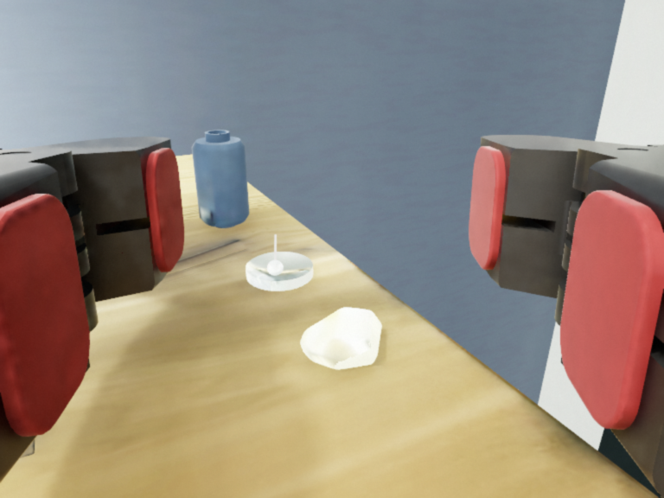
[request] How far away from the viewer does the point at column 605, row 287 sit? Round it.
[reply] 3 in
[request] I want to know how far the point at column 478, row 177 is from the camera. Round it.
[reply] 6 in
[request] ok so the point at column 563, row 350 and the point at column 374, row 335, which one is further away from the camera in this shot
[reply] the point at column 374, row 335
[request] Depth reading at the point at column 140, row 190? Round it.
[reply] 5 in
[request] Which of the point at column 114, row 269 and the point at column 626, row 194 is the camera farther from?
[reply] the point at column 114, row 269
